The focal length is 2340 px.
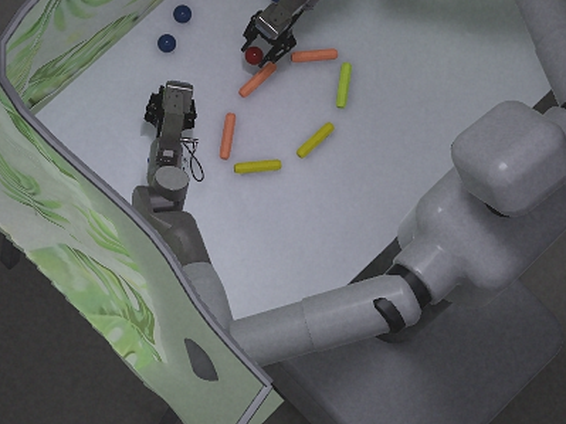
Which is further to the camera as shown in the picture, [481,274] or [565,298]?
[565,298]

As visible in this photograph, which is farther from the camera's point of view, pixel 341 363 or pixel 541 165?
pixel 341 363

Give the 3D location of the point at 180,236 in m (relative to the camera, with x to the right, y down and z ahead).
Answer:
(-0.168, 0.040, 3.859)

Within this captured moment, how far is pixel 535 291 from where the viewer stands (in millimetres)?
4976

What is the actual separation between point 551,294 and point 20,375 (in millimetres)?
1134

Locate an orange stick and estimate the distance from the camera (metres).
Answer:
(231,125), 4.174 metres

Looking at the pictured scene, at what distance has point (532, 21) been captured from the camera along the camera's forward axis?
12.804 ft

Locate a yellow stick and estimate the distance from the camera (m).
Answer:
(277, 166), 4.170 m

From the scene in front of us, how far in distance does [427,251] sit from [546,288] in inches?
52.17

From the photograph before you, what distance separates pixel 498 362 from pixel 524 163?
4.025 ft

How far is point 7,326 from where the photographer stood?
4.801m

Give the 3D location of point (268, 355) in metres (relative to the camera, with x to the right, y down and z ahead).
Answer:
(-0.023, 0.227, 3.716)

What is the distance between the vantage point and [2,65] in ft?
11.230

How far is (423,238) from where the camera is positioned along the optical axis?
3718 millimetres

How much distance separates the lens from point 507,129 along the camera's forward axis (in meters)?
3.541

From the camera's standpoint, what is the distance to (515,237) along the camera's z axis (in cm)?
370.2

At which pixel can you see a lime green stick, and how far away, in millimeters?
(343, 85), 4220 millimeters

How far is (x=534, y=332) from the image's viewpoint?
184.72 inches

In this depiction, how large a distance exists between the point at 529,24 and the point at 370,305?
58.0cm

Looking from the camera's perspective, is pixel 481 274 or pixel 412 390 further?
pixel 412 390
